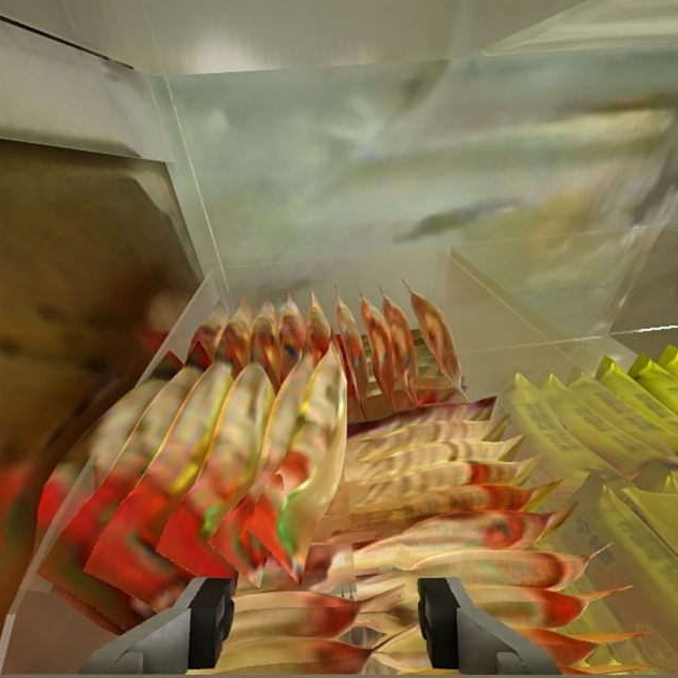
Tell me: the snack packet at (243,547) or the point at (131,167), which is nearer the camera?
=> snack packet at (243,547)
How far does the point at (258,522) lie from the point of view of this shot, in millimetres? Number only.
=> 115
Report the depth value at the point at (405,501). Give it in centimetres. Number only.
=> 19.2
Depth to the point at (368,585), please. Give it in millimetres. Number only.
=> 156
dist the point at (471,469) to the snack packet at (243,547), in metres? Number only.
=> 0.128
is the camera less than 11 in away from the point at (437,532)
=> yes
